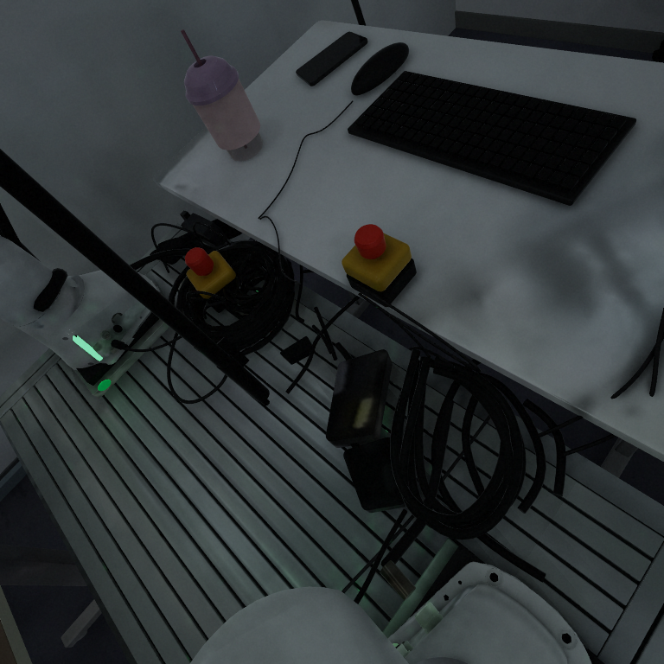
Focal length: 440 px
The direct distance between the keyboard at column 486, row 139 and the mouse at column 371, row 79 works out to thirty-two centimetres.
Measured from the camera, the keyboard at column 486, row 139 is seventy-two centimetres away.
In the real scene, the emergency stop button at column 209, row 266 and the point at column 181, row 553 are separated by forty-six centimetres, point to point.
The point at column 565, row 66 lies at roughly seventy-eight centimetres from the camera.
Of the two, the mouse at column 371, row 79 and the emergency stop button at column 209, row 266, the one nearest the camera is the emergency stop button.
The camera's distance to the phone at column 320, row 71 comes out to ninety-nine centimetres.
The point at column 649, row 446 lies at roughly forty-seven centimetres from the camera.
In the real scene, the point at column 656, row 252 and the phone at column 320, row 71 are separated by seventy-eight centimetres, point to point.
